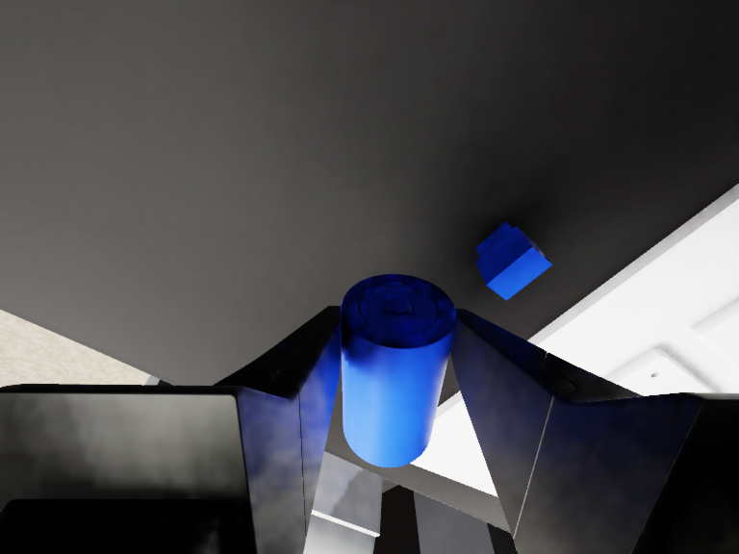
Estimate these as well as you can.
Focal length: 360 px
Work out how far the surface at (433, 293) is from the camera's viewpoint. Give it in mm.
Approx. 109 millimeters.
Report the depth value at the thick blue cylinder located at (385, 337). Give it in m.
Approx. 0.094 meters.
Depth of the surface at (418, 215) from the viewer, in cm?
Approx. 14.7 centimeters.
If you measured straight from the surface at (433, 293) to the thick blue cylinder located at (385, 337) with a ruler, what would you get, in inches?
Approx. 0.9 inches.
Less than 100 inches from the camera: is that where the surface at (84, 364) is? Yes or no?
Yes.
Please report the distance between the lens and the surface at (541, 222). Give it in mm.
Approx. 151 millimeters.
